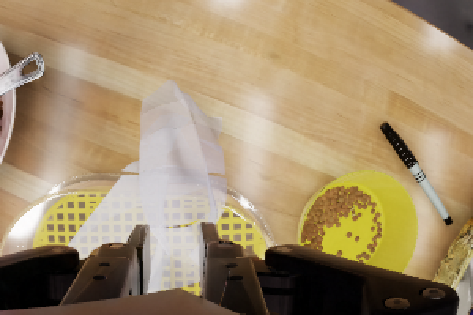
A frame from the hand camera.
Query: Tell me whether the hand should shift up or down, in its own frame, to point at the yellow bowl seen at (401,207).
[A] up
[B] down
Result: [B]
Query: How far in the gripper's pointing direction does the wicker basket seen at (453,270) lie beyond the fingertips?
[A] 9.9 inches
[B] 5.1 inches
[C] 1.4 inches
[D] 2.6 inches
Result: [B]
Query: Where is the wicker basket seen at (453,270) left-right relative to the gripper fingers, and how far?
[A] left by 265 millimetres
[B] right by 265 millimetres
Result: [B]
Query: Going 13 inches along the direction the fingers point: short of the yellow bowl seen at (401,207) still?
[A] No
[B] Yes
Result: [A]
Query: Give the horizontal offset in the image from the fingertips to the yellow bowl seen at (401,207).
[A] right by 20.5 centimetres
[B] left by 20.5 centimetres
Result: [A]
